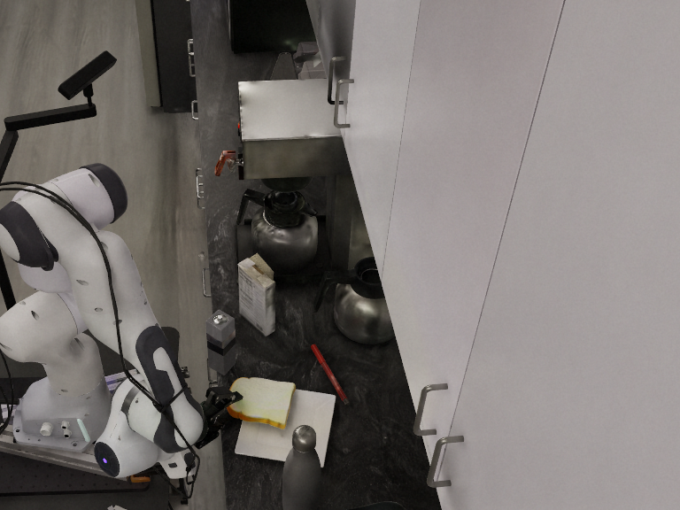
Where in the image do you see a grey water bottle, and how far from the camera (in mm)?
(302, 484), 1545 mm

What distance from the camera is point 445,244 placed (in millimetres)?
1086

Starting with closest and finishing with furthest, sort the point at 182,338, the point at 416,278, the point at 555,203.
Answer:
the point at 555,203
the point at 416,278
the point at 182,338

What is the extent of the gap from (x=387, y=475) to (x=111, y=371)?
2.366ft

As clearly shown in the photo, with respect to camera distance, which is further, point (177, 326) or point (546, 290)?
point (177, 326)

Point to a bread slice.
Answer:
(264, 401)

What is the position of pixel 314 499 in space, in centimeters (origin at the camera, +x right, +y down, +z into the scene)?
(-4.7, 45.4, 160.0)

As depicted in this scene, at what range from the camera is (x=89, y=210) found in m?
1.344

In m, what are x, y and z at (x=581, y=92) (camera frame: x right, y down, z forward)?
(0.189, -0.127, 0.686)

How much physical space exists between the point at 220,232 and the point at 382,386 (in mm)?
621

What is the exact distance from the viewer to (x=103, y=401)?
1.787 m

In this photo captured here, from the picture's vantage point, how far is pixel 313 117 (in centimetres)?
185.2

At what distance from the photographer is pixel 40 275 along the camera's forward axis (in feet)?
4.852

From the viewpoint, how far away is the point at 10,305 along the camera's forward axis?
1986mm

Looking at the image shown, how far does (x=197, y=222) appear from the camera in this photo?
352.0 centimetres

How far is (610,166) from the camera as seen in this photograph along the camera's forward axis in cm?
64.6

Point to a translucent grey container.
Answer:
[216,331]

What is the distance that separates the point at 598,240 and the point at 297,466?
971mm

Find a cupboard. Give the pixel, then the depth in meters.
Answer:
(478, 122), 0.933 meters

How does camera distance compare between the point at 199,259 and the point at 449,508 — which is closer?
the point at 449,508

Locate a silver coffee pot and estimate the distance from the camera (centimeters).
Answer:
[295, 241], 205.4 centimeters

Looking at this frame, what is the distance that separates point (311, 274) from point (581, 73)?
1442 millimetres
